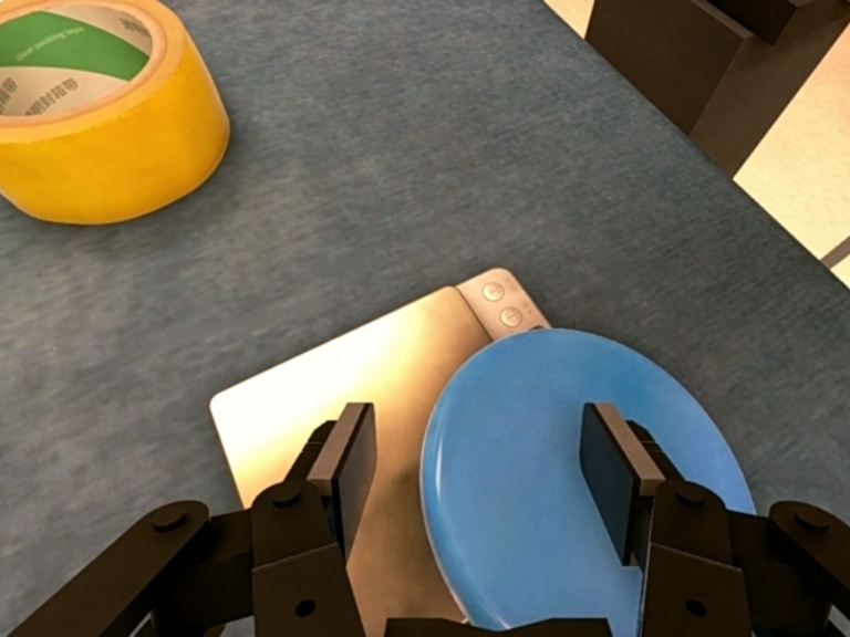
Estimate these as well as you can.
the yellow tape roll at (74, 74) from fingertips, gripper axes (centimetres) ... left 20.2, up 12.1, forward 14.6
forward end effector travel left to the surface at (398, 45) (centimetres) ... 20.6
the surface at (85, 279) vertical offset from gripper line, tool frame (centimetres) ... up 2.8
in-plane offset from the gripper's centerline to the surface at (300, 115) (centimetres) ... left 9.3, up 10.3
up/down move to align with the surface at (398, 45) (tool frame) (centimetres) ... up 14.8
fingertip plane to the surface at (85, 279) (centimetres) ... 8.1
gripper advance to level with the surface at (300, 115) (centimetres) ... 15.9
fingertip-to-surface at (85, 279) lateral offset (centimetres) ... left 16.7
